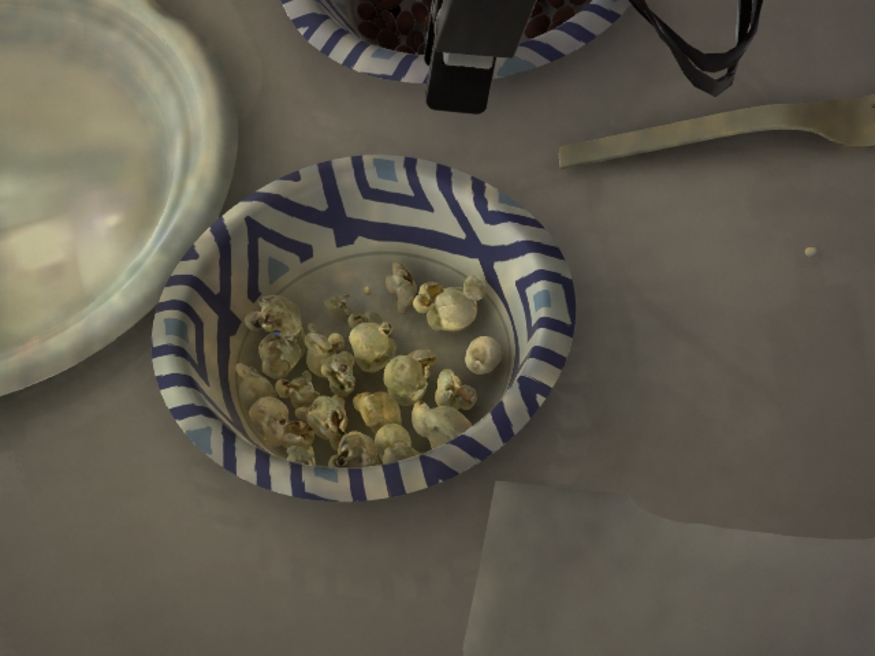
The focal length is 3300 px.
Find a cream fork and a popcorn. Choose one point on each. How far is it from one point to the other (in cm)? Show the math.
Cream fork: at (853, 112), depth ~ 122.7 cm
Popcorn: at (461, 304), depth ~ 118.6 cm
Gap across the image ~ 16.3 cm
Depth gap = 122.7 - 118.6 = 4.1 cm
Total distance = sqrt(gap across the image**2 + depth gap**2) = sqrt(16.3**2 + 4.1**2) = 16.8 cm
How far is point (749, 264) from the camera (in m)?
1.20
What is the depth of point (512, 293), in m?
1.18
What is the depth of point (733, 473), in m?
1.14
